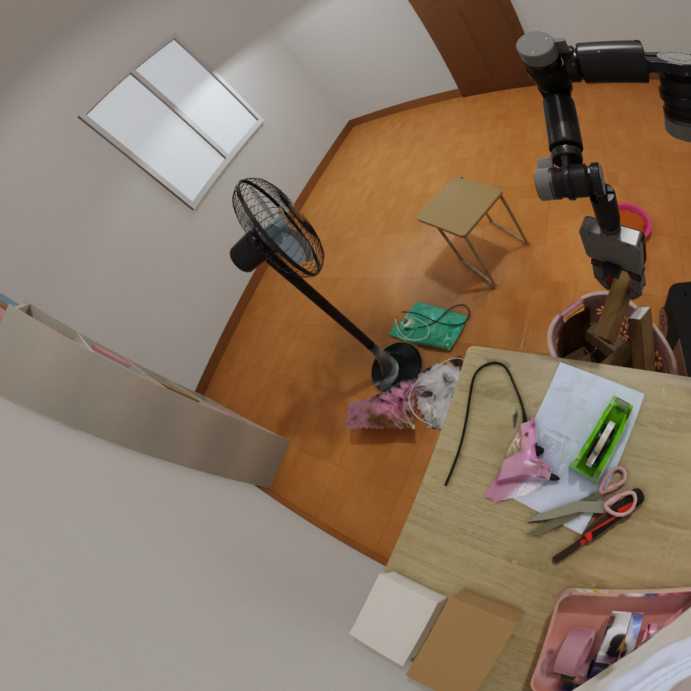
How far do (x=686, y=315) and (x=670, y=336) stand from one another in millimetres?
123

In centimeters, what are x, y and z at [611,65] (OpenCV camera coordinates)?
(43.7, -46.0, 31.9)

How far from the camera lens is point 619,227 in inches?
19.65

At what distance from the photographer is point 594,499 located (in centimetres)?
51.9

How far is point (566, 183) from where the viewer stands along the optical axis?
452 millimetres

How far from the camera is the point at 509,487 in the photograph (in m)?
0.641

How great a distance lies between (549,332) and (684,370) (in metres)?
0.588

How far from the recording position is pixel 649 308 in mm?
780

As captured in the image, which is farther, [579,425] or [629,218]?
[629,218]

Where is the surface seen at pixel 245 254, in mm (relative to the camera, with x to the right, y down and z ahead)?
(-328, -299, 1093)

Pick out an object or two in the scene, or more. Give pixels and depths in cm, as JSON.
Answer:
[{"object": "green plastic bag", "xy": [426, 322], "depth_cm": 187.8}, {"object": "standing fan", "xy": [387, 374], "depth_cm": 183.0}, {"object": "pink roll", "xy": [570, 662], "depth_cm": 32.8}, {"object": "white box", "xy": [395, 609], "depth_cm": 57.9}, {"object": "brown box", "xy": [459, 640], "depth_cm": 45.6}]

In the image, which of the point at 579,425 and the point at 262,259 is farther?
the point at 262,259

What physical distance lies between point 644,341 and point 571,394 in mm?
451

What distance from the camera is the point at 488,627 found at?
1.449ft

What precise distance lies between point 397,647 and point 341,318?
1.209m

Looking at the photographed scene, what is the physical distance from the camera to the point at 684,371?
832mm

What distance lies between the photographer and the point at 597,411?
0.597 m

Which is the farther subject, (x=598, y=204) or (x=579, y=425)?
(x=579, y=425)
